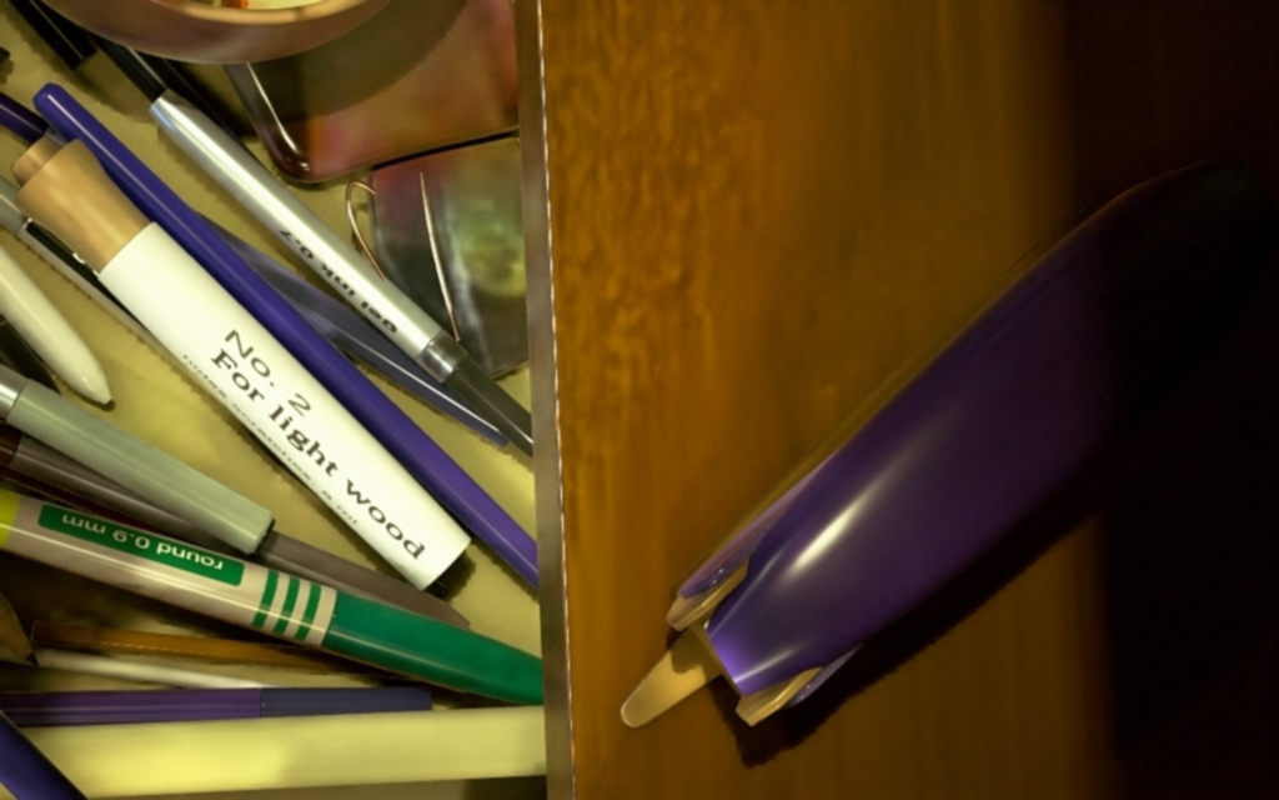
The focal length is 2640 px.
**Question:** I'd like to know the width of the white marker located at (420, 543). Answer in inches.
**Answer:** About 0.7 inches.

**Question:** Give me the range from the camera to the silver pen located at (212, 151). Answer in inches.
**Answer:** About 21.4 inches.

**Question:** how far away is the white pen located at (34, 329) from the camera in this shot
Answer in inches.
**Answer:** The camera is 21.2 inches from the white pen located at (34, 329).

